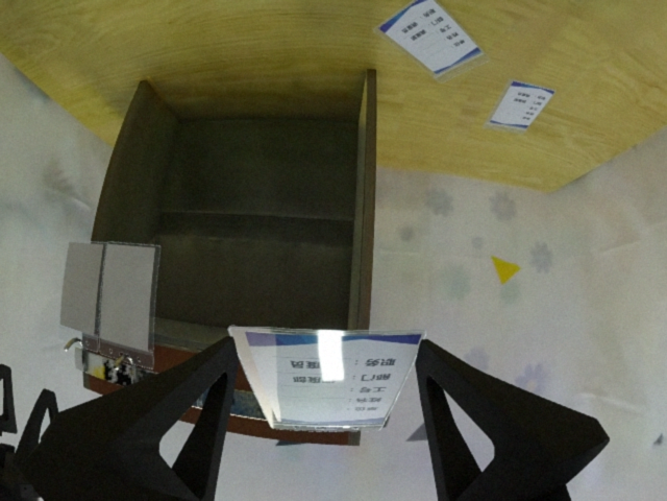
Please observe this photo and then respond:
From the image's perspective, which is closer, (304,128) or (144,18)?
(144,18)

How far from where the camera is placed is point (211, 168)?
411 millimetres

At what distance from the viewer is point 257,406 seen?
24.2cm

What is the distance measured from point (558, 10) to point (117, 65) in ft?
1.707

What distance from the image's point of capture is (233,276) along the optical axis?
395 millimetres

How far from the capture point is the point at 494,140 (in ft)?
1.380

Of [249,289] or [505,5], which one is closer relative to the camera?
[505,5]

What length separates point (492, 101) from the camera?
32.9 centimetres

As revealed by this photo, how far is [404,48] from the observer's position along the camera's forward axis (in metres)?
0.265

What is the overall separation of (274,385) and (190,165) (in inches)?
15.59

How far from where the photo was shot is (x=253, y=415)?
240 mm

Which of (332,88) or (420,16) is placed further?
(332,88)

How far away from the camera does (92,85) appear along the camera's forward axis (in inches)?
11.37

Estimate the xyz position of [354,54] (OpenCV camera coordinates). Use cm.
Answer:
(2.4, -22.4, 28.6)

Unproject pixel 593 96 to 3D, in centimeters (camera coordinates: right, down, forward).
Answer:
(35.2, -20.8, 25.0)

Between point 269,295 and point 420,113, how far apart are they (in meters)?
0.338

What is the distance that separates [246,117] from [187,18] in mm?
208

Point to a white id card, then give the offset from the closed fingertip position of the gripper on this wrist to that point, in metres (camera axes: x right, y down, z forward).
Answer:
(312, 375), offset (-0.007, 0.015, 0.011)
